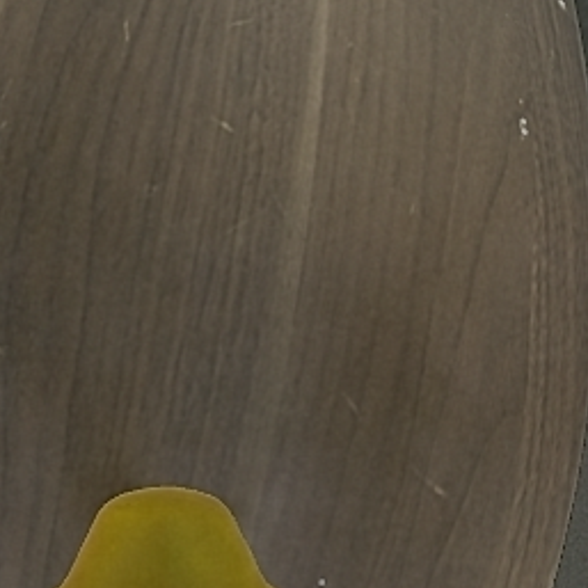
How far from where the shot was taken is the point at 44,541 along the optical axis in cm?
13.9

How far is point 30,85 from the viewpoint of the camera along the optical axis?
16.4 centimetres

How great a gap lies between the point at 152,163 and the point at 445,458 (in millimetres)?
121

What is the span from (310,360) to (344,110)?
0.080 m

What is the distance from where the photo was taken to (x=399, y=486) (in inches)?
6.48

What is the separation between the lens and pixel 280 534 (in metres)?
0.154

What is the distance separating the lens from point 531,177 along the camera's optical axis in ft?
0.643

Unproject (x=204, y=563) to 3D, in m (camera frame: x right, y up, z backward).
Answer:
(-0.009, -0.029, -0.059)

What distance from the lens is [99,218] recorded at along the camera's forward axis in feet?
0.524

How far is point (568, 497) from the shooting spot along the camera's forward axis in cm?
17.8

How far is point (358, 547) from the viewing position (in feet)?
0.521

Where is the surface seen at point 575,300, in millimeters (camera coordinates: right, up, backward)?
(98, 2, -191)

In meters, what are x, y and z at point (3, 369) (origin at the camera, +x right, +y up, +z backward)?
(-0.079, -0.019, -0.146)

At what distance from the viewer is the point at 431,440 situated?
16.9 centimetres

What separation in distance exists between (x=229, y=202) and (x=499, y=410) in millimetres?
102
